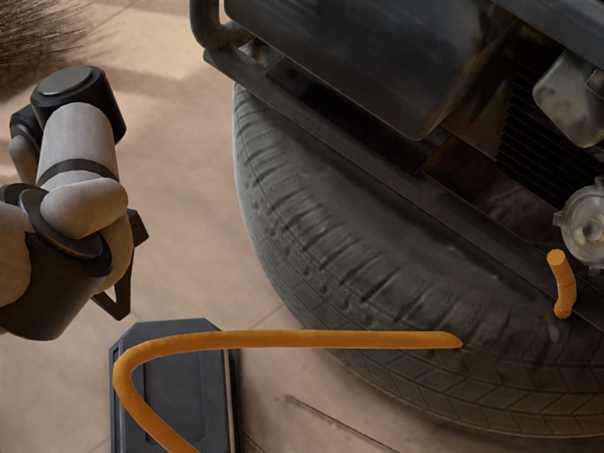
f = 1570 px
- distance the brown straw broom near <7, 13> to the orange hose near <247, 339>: 59 centimetres
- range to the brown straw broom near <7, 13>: 169 centimetres
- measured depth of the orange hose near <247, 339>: 127 centimetres
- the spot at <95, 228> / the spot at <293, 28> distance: 39 centimetres
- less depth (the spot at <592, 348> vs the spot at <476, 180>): the spot at <592, 348>
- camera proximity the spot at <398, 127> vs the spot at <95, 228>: the spot at <95, 228>
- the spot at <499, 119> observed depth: 133 centimetres
